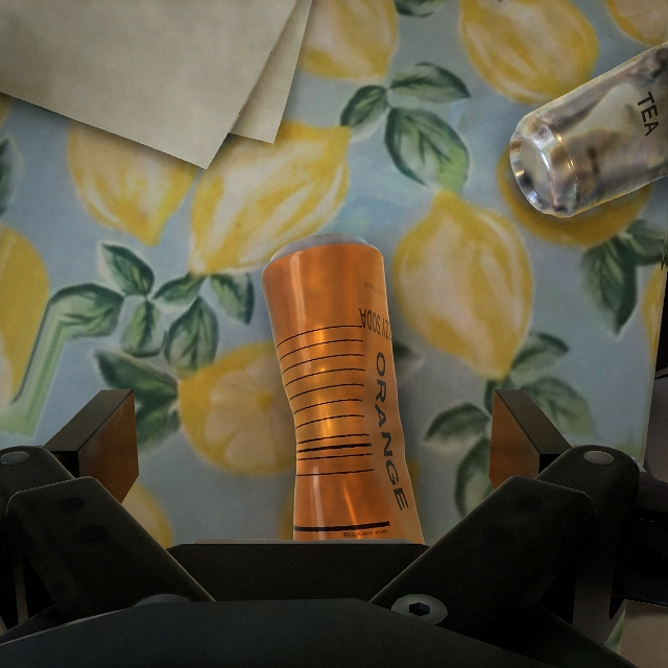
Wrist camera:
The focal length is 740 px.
Operator: Which of the orange can located at column 324, row 278 and the spot at pixel column 421, row 248 is at the front, depth-wise? Tell me briefly.
Robot: The orange can located at column 324, row 278 sits closer.
Operator: Find the depth of the silver can located at column 628, row 132. Answer in cm. Tell me briefly.
Robot: Estimated at 33.4 centimetres.
Operator: Does the gap between the lens and the spot at pixel column 42, row 491 exceed 5 centimetres?
Robot: Yes
Operator: Find the distance between the spot at pixel column 144, row 592 and the camera. Answer in cm. Tell me briefly.
Robot: About 7.4 centimetres from the camera.
Operator: camera to the spot at pixel column 19, row 462 distance pls
Answer in cm. Tell me briefly.
Robot: Approximately 11.6 centimetres.
Operator: If you measured from the camera, would the spot at pixel column 651, row 613 or the spot at pixel column 347, row 299 be closer? Tell me briefly.
Robot: The closer one is the spot at pixel column 347, row 299.
Operator: What is the depth value of the spot at pixel column 277, row 472? Answer in cm. Tell me briefly.
Robot: Roughly 35.2 centimetres.
Operator: Measure the straight-line distance from the silver can located at column 628, row 132 to the orange can located at column 324, row 278. Answer in cm. Tell me briefly.
Robot: Straight line: 15.6 centimetres.
